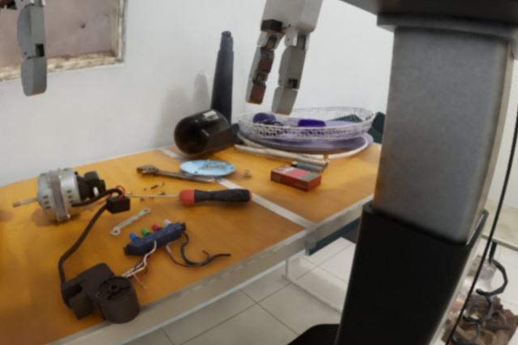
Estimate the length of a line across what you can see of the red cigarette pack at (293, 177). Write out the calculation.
Physical size ≈ 10.4 cm
Opposite edges: (270, 171), (319, 185)
Size in the image = √((319 − 270)² + (185 − 171)²) = 51 px
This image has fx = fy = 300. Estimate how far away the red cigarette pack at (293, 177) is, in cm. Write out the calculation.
Depth = focal length × physical size / size in the image = 300 × 10.4 / 51 = 61.2 cm
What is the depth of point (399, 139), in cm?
30.8
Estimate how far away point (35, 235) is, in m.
0.350
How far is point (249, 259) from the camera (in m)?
0.373
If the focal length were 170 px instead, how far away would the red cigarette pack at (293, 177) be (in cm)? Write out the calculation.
Depth = focal length × physical size / size in the image = 170 × 10.4 / 51 = 34.7 cm
